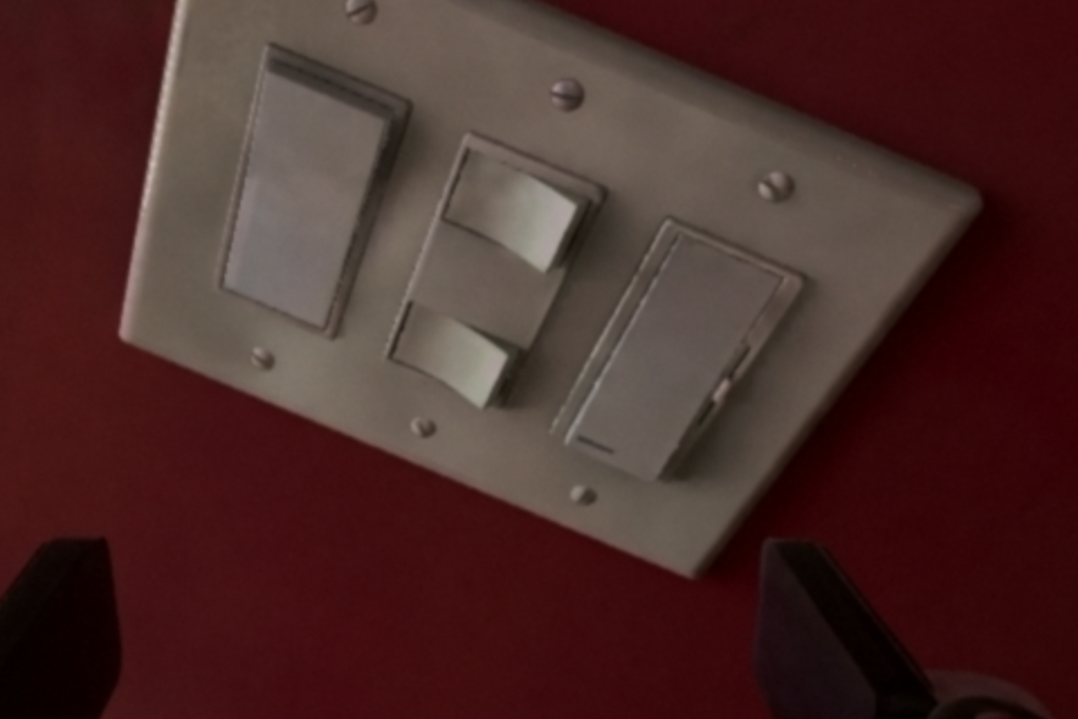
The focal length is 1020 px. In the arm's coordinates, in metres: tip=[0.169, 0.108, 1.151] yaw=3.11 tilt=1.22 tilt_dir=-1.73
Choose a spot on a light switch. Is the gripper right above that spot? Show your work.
Light switch: at (508, 205)
Going straight down, the gripper lands: below the picture
Offset right in the picture ≈ 0.014 m
Offset up in the picture ≈ 0.098 m
Picture right, in the arm's axes = (cos(yaw), sin(yaw)) = (cos(3.11), sin(3.11)) = (-1.000, 0.032)
Picture up, in the arm's axes = (-sin(yaw), cos(yaw)) = (-0.032, -1.000)
Move = offset right × picture right + offset up × picture up = 0.014 × (-1.000, 0.032) + 0.098 × (-0.032, -1.000) = (-0.017, -0.098) m
New position = tip + move = (0.169, 0.108) + (-0.017, -0.098) = (0.152, 0.010) m
Length of the move = √((-0.017)² + (-0.098)²) = 0.099 m
Lined up (within 0.02 m)? 0.099 ≥ 0.02, so no
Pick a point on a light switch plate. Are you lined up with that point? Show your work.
Light switch plate: at (582, 102)
Going straight down, the gripper lands: below the picture
Offset right in the picture ≈ 0.019 m
Offset up in the picture ≈ 0.098 m
Picture right, in the arm's axes = (cos(yaw), sin(yaw)) = (cos(3.11), sin(3.11)) = (-1.000, 0.032)
Picture up, in the arm's axes = (-sin(yaw), cos(yaw)) = (-0.032, -1.000)
Move = offset right × picture right + offset up × picture up = 0.019 × (-1.000, 0.032) + 0.098 × (-0.032, -1.000) = (-0.022, -0.097) m
New position = tip + move = (0.169, 0.108) + (-0.022, -0.097) = (0.147, 0.011) m
Length of the move = √((-0.022)² + (-0.097)²) = 0.099 m
Lined up (within 0.02 m)? 0.099 ≥ 0.02, so no
